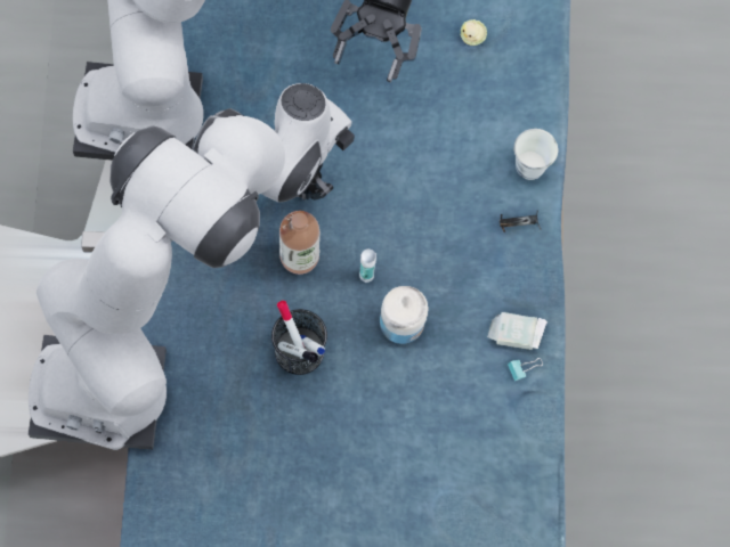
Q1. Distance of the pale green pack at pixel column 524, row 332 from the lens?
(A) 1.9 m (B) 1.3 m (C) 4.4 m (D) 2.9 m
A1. (D)

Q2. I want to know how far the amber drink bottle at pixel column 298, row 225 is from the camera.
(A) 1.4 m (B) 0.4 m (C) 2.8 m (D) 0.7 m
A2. (C)

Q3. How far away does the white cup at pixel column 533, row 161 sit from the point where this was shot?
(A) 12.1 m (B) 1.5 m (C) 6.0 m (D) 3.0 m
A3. (D)

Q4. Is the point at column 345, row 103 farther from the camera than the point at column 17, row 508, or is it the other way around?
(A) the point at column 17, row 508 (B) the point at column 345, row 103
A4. (A)

